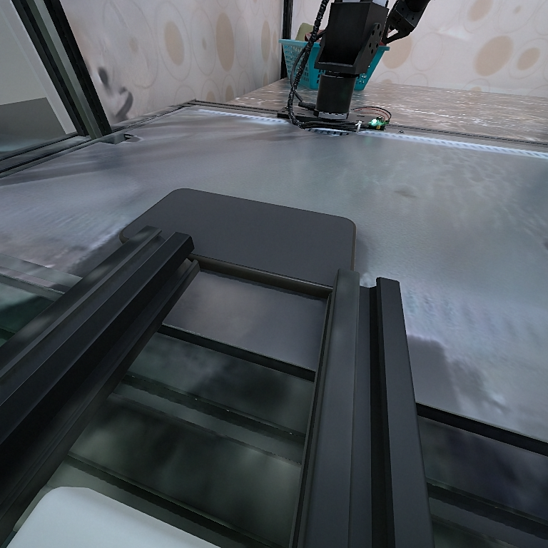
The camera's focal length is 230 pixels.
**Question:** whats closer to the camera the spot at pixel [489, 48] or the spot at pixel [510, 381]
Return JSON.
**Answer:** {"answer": "spot at pixel [510, 381]"}

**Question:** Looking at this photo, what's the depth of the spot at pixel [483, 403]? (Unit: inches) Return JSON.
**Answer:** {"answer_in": 3.9}

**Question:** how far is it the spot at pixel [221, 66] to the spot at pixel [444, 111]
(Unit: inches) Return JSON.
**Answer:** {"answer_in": 22.7}

